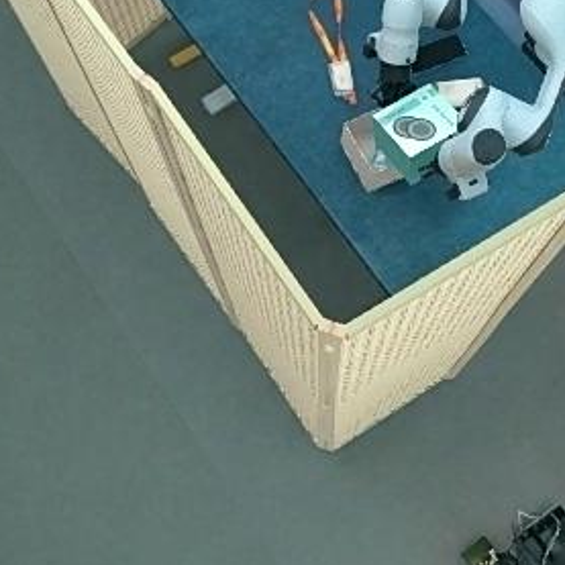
[request] How far would I have to move to get from the white badge at pixel (337, 78) to the smartphone at pixel (421, 64) in a straight line? Answer in a sentence.
[reply] distance from the white badge at pixel (337, 78) to the smartphone at pixel (421, 64) is roughly 0.8 ft
[request] Who is nearer to the camera, point (474, 300) or point (545, 180)? Answer in a sentence.
[reply] The nearer to the camera, of point (474, 300) and point (545, 180), is point (474, 300).
[request] Depth reading at the white badge at pixel (337, 78)? Answer in a sentence.
[reply] The estimated depth of the white badge at pixel (337, 78) from the camera is 7.4 ft.
